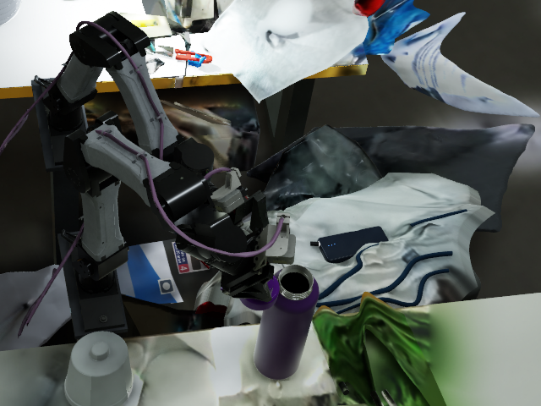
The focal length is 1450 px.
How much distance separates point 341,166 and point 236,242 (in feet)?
3.78

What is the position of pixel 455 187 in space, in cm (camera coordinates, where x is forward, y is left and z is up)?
(320.8, -40.8, 3.5)

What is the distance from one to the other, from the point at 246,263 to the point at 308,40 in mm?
953

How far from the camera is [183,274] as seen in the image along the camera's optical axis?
3.08 m

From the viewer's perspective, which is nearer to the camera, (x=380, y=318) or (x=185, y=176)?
(x=185, y=176)

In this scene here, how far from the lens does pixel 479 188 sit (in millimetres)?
3493

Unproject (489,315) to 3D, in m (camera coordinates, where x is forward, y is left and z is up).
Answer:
(2.825, -0.425, -0.220)

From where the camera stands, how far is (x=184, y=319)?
302.3 cm

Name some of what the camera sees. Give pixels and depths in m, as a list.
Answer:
- purple thermos (303, 296): 2.472 m
- grey-white sheet (272, 35): 3.085 m
- white thread cone (106, 362): 2.539 m
- green cloth (340, 336): 2.751 m
- dark navy power bank (352, 243): 2.979 m

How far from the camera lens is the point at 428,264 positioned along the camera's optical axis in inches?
115.33

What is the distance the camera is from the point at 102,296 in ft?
8.86

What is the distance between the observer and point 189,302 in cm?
303.8

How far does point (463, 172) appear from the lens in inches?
138.14

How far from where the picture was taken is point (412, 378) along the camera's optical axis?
270.5 centimetres

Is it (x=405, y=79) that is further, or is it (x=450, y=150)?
(x=450, y=150)

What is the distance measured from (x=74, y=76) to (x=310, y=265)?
1.997 ft

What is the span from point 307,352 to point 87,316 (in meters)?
0.42

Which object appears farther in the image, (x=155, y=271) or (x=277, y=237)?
(x=155, y=271)
